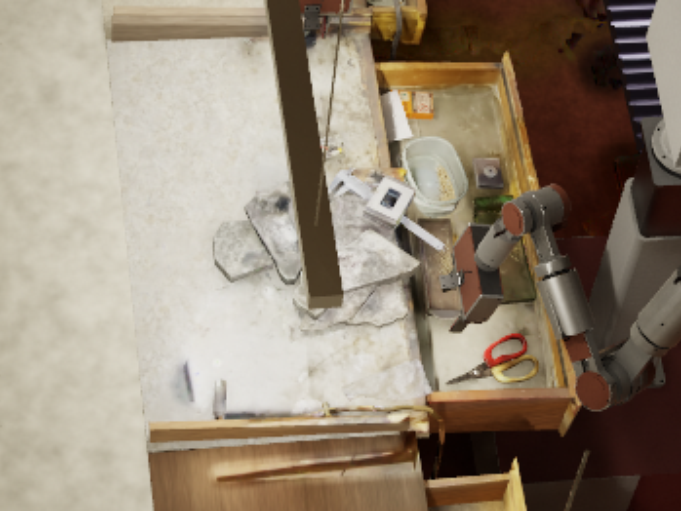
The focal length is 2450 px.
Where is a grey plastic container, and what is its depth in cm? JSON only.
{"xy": [424, 166], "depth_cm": 473.9}
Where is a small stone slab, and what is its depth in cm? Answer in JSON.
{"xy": [246, 252], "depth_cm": 443.3}
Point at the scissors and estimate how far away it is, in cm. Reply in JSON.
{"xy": [479, 371], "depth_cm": 451.9}
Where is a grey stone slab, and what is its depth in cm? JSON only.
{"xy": [381, 311], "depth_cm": 440.5}
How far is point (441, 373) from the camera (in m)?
4.511
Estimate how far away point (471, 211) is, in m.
4.712
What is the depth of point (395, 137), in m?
4.748
